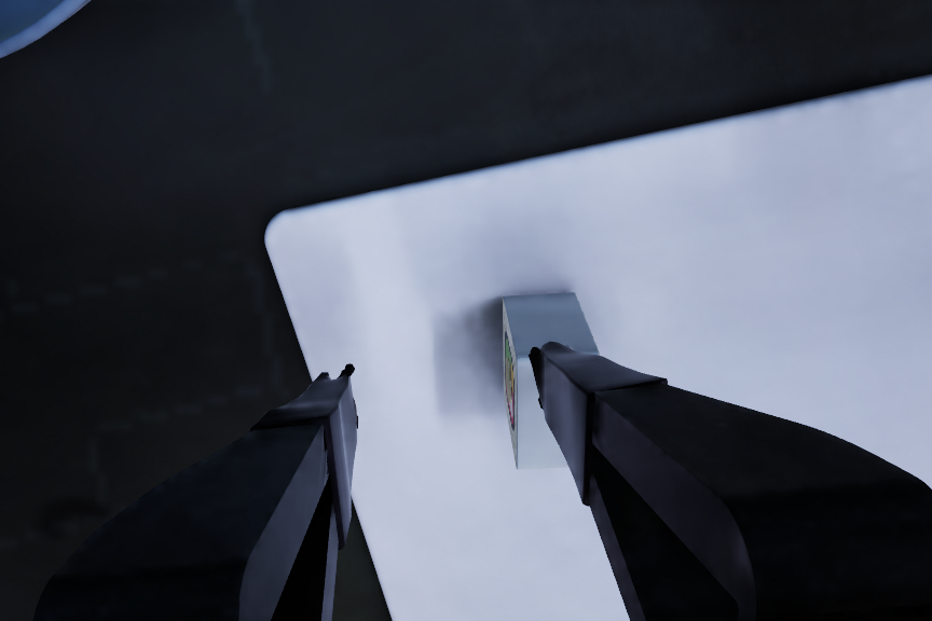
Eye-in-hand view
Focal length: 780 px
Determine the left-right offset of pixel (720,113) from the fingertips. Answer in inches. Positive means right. 3.3
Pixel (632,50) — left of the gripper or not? No
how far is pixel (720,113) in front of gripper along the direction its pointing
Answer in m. 0.084
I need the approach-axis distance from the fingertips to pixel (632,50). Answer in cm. 8.6
